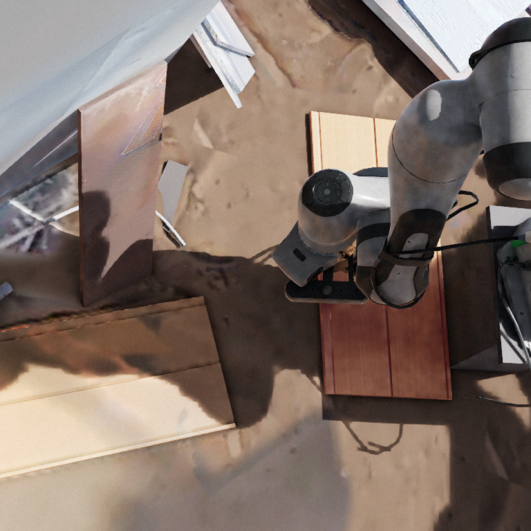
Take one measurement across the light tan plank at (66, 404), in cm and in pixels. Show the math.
Physical size: about 20.1 cm
Edges: (49, 322), (79, 461)
Size in pixels = sqrt((79 - 49)^2 + (461 - 322)^2) = 142 px
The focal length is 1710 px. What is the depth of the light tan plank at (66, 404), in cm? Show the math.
Distance = focal length * physical size / size in pixels = 1710 * 20.1 / 142 = 242.0 cm
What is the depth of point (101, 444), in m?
2.417
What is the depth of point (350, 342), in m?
2.620
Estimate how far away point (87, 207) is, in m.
2.335
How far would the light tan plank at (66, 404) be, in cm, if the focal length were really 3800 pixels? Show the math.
Distance = focal length * physical size / size in pixels = 3800 * 20.1 / 142 = 537.9 cm
